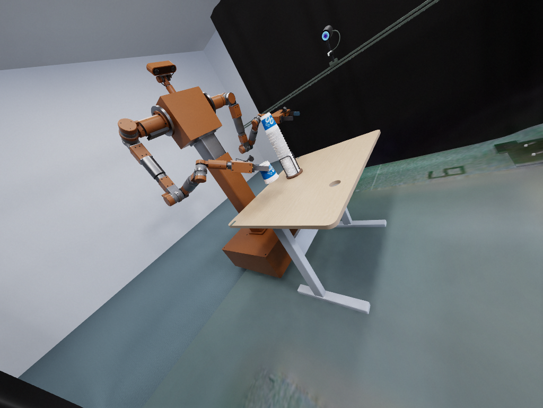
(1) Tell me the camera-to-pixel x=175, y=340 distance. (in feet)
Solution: 4.2 feet
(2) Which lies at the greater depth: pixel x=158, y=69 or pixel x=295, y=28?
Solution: Pixel x=295, y=28
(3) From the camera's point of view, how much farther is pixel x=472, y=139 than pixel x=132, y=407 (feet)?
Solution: 1.3 feet
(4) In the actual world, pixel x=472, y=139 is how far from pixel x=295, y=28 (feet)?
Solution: 5.7 feet
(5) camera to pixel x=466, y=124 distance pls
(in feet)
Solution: 4.6 feet
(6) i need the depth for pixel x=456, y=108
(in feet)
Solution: 4.5 feet
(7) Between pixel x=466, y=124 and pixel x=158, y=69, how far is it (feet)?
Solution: 7.1 feet
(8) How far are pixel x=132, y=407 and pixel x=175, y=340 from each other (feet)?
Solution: 1.1 feet
